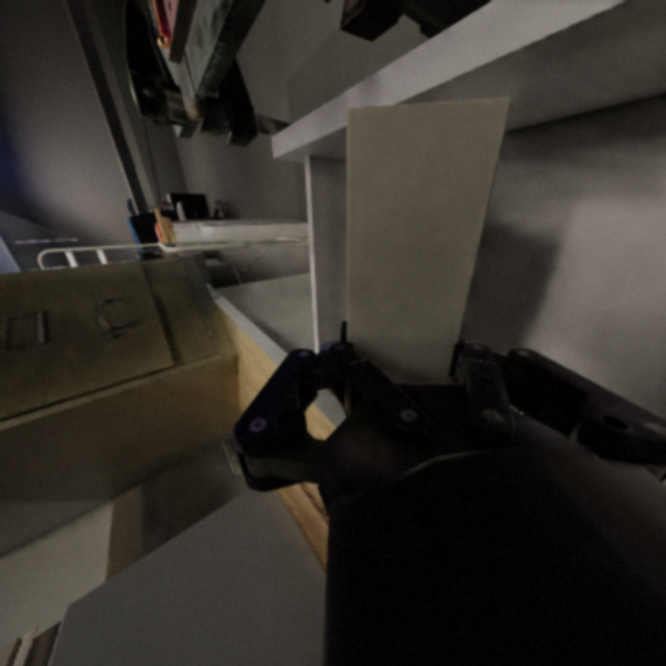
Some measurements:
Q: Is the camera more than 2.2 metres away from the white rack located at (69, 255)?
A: no
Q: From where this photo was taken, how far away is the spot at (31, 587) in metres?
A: 0.640 metres
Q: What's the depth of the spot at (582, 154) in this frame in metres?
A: 0.157 metres
